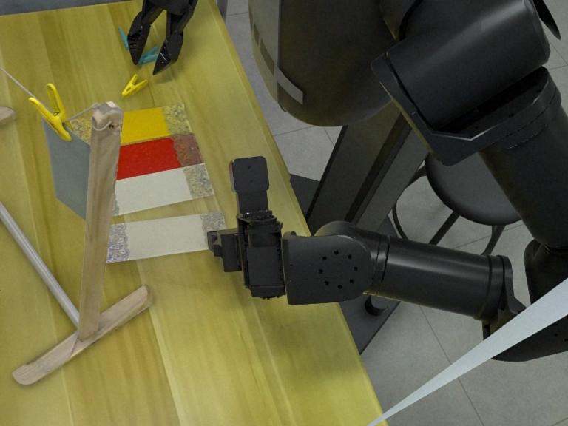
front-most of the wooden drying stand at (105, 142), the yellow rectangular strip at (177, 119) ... wooden drying stand
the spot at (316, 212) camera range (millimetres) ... 1363
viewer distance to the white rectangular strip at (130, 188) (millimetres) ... 1002
